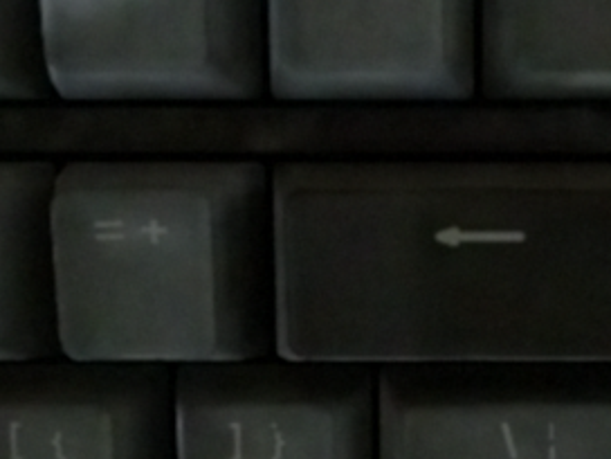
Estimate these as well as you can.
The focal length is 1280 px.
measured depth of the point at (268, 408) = 11.2 cm.
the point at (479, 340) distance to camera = 10.7 cm.
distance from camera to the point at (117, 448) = 11.4 cm.
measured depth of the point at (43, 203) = 11.8 cm.
